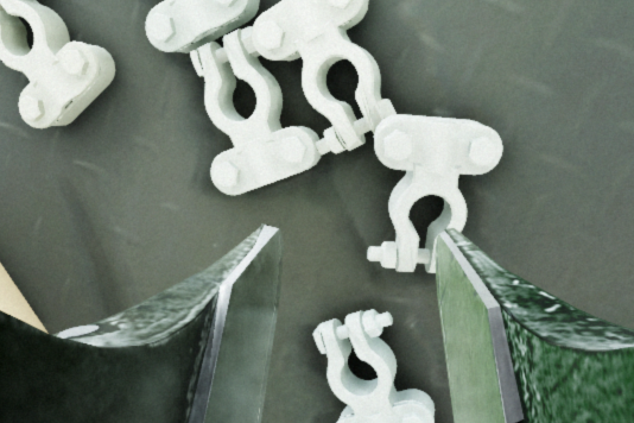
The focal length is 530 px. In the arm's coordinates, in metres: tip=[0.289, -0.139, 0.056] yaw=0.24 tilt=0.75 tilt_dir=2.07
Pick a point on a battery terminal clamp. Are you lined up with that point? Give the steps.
Battery terminal clamp: pixel (63, 98)
Spot straight below the gripper: (396, 185)
Gap right in the picture ≈ -0.143 m
Gap up in the picture ≈ 0.032 m
Picture right, in the arm's axes = (cos(yaw), sin(yaw)) = (cos(0.24), sin(0.24)) = (0.971, 0.238)
Picture up, in the arm's axes = (-sin(yaw), cos(yaw)) = (-0.238, 0.971)
Move = gap right · picture right + gap up · picture up = -0.143 · (0.971, 0.238) + 0.032 · (-0.238, 0.971) = (-0.146, -0.003) m
Goal = tip + move = (0.289, -0.139) + (-0.146, -0.003) = (0.143, -0.142) m
Length of the move = √((-0.146)² + (-0.003)²) = 0.146 m
Lined up (within 0.02 m)? 0.146 ≥ 0.02, so no
